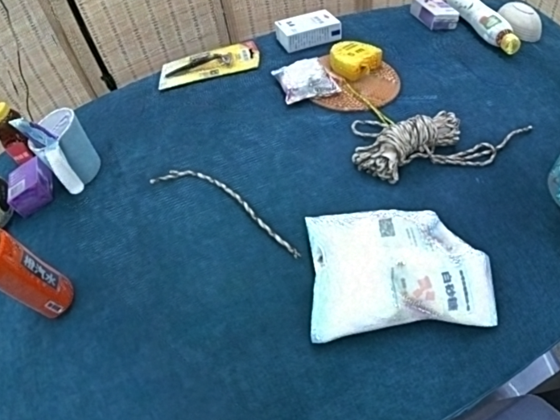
The estimated depth of the cup @ [63, 154] from the camera is 43.1 cm.
From the look of it, the white plastic package @ [384, 250] is 34.8 cm from the camera.
The woven coaster @ [385, 81] lies at roughly 54.2 cm from the camera.
The spot at pixel [463, 318] appears at a camera distance of 31.1 cm.
Of the two, the spot at pixel [428, 314] and the spot at pixel [32, 141], the one nearest the camera is the spot at pixel [428, 314].
Between the spot at pixel [434, 298] and the spot at pixel [350, 96], the one more in the foreground is the spot at pixel [434, 298].
